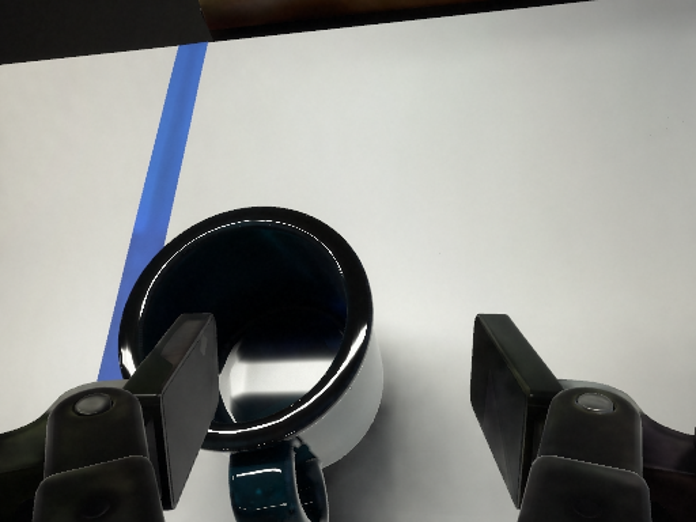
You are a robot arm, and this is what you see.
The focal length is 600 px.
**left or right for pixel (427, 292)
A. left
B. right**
B.

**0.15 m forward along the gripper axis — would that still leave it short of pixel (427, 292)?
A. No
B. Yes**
B.

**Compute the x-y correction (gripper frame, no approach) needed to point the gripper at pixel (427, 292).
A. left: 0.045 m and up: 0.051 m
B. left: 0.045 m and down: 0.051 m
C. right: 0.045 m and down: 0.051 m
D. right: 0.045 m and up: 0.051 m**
C.

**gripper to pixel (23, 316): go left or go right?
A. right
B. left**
B.

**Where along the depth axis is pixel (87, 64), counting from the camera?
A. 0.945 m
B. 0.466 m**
B.

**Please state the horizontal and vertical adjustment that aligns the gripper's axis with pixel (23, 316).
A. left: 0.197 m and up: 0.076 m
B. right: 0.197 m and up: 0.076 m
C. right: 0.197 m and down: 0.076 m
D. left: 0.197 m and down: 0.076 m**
D.

